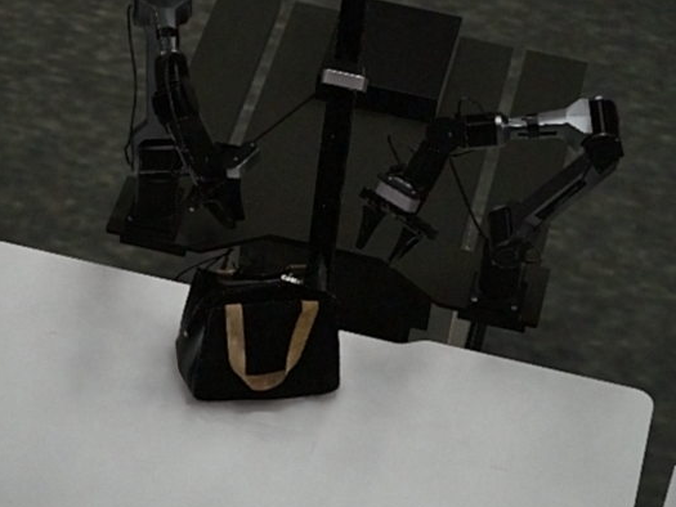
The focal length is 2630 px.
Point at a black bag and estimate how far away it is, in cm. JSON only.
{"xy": [237, 332], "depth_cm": 424.7}
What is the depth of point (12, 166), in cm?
582.1
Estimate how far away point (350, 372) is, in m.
4.40
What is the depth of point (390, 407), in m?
4.35
